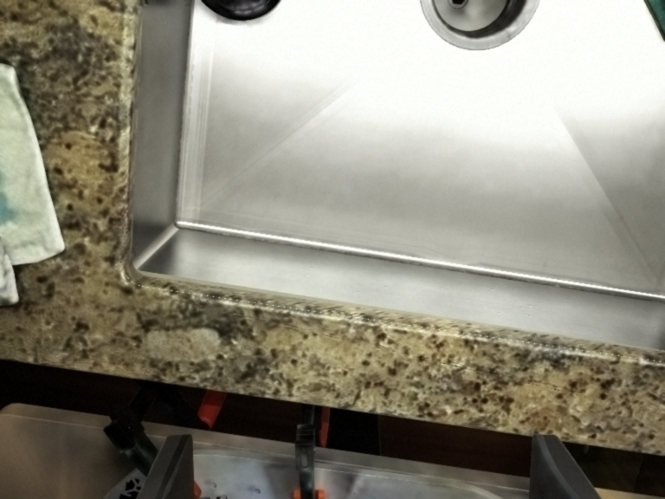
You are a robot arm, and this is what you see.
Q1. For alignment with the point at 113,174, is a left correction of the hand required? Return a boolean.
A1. True

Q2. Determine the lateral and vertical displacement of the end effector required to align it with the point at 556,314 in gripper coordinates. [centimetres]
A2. Right by 19.5 cm, down by 8.0 cm

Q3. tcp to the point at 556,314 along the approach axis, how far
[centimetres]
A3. 37.7 cm

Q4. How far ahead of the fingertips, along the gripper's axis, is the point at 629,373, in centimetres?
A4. 31.2 cm

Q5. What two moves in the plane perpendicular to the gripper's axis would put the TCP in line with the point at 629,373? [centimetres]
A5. Right by 23.4 cm, down by 11.0 cm

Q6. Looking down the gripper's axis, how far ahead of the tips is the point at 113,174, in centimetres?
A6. 30.7 cm

